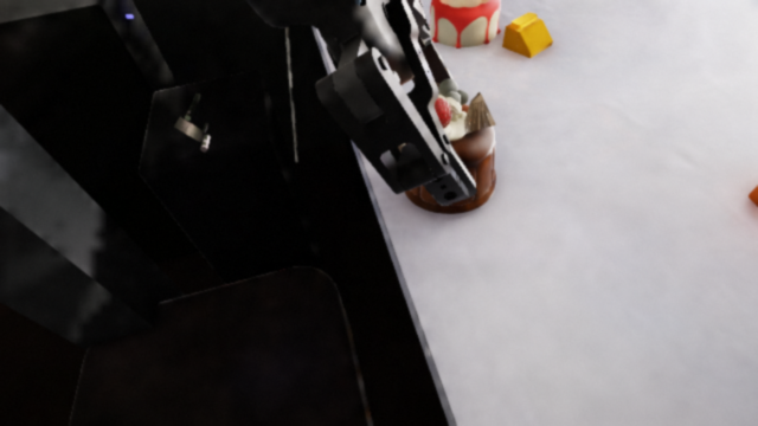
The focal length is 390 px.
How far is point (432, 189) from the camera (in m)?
0.20
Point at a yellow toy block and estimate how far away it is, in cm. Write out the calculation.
Position in the image: (530, 30)
Opposite edges: (506, 48), (545, 25)
Apparent size = √((545 - 506)² + (48 - 25)²) = 45 px
Real size ≈ 3.9 cm
Depth = focal length · real size / apparent size = 390 · 3.9 / 45 = 33.8 cm
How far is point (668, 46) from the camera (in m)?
0.34
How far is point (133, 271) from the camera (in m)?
0.76
